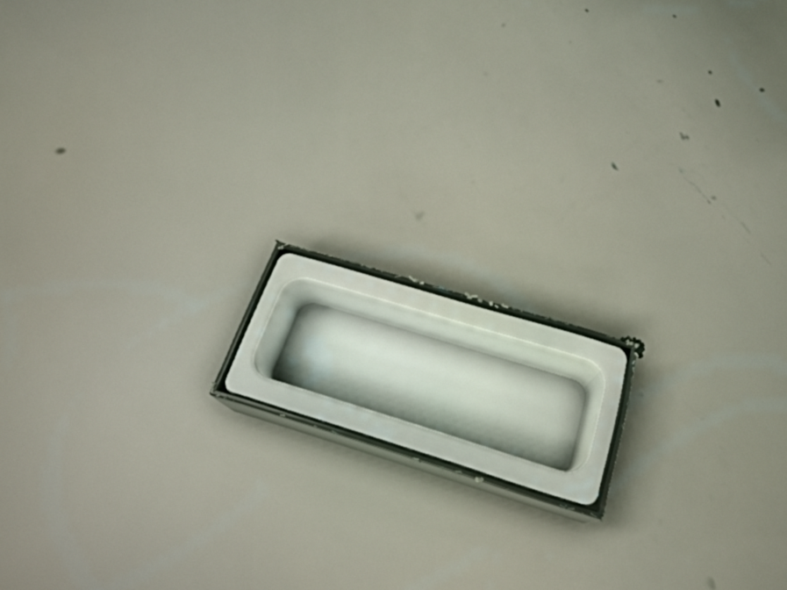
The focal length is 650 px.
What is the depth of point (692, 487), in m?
0.185
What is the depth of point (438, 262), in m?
0.209
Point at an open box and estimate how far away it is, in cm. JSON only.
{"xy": [376, 384], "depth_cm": 19.0}
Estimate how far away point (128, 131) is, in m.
0.226
